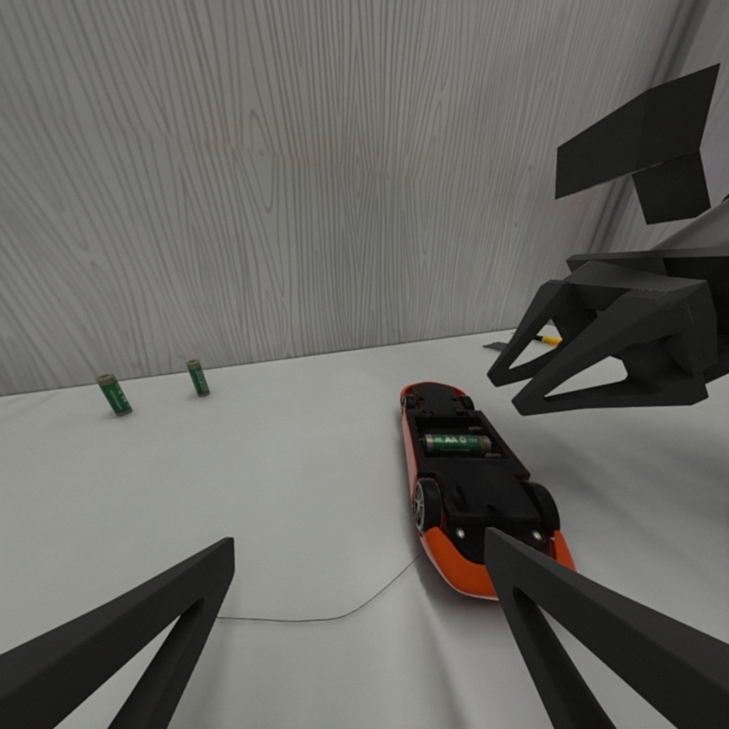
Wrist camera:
### Find the distance between the green battery at column 460, row 444 and point column 628, row 168. Use cm.
16.5 cm

### Find the distance between point column 406, row 253 and point column 143, row 575. Use cm.
49.0 cm

### Find the distance between point column 112, row 192 and point column 231, row 417. Use cm.
31.0 cm

